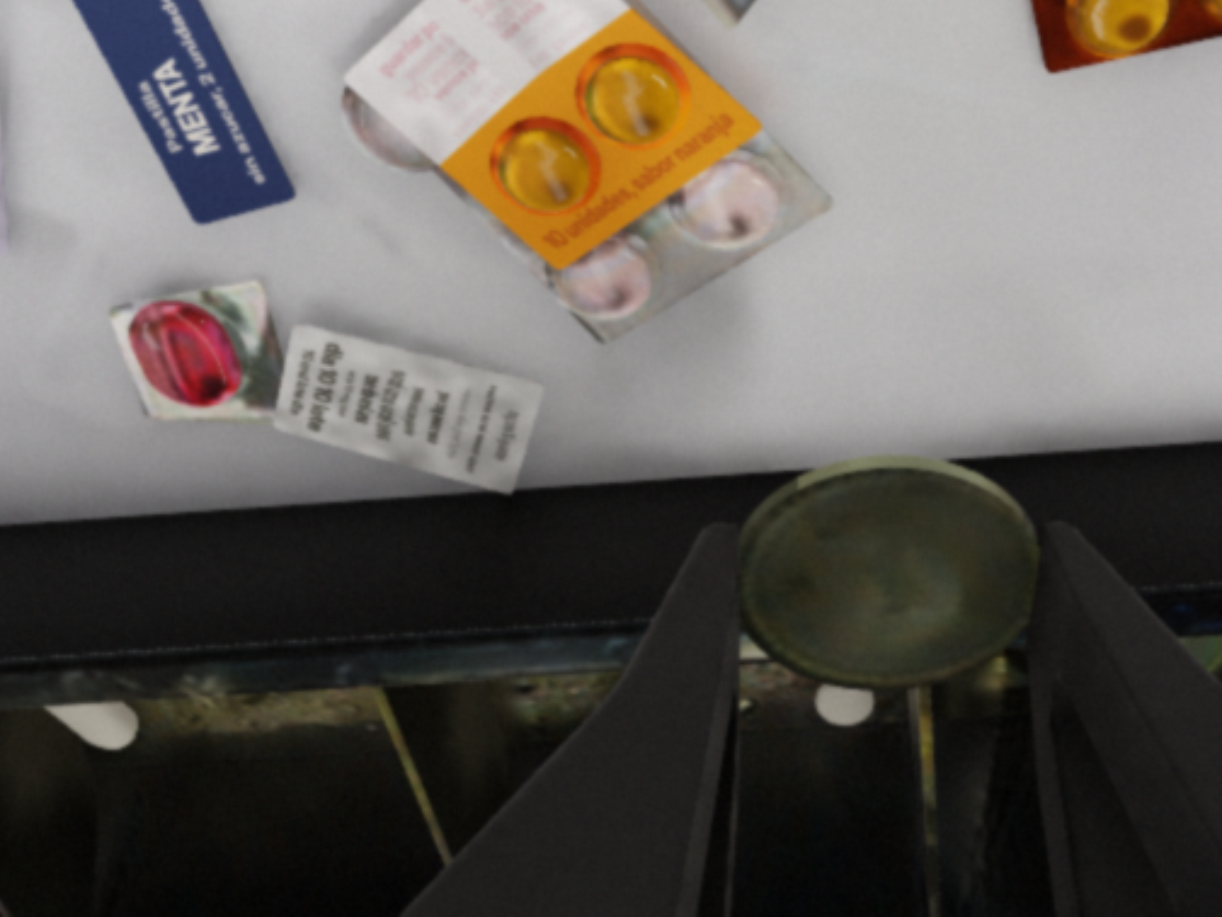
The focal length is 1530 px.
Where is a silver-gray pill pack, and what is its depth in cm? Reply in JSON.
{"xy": [406, 406], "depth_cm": 20.1}
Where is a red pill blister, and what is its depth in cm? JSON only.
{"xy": [202, 343], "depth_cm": 19.1}
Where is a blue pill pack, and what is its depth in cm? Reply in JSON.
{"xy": [197, 127], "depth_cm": 17.5}
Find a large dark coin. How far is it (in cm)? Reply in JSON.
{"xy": [820, 583], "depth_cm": 14.8}
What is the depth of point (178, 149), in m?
0.18
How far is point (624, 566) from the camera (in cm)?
20.0
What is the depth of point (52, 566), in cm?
21.1
